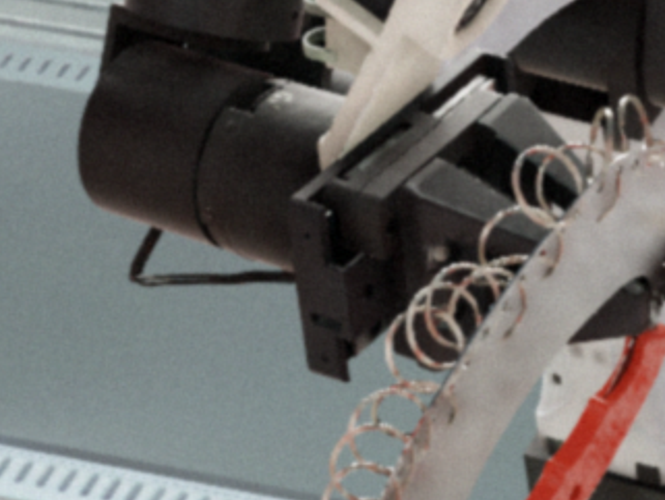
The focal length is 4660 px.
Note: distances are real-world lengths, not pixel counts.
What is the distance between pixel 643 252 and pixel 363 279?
8.9 cm

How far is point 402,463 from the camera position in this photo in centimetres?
129.0

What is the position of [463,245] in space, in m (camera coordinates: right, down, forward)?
(0.039, -0.001, 1.401)

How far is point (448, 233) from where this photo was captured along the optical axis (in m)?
1.389

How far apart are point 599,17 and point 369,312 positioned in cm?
35.6

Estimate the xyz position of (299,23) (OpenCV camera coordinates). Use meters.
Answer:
(-0.010, -0.071, 1.471)

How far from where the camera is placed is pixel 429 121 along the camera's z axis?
1417 mm

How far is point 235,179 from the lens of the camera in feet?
4.726

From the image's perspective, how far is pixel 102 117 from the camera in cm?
147.0

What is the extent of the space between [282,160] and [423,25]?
88 mm

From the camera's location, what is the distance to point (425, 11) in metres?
1.362

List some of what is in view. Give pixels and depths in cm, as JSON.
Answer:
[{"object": "keyring", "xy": [458, 434], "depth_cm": 131.3}]

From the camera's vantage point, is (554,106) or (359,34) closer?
(359,34)

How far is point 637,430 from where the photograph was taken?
1.882 m

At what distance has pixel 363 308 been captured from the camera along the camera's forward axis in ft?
4.608

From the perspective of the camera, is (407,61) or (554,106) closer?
(407,61)

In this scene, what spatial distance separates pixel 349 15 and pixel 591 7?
0.371 metres
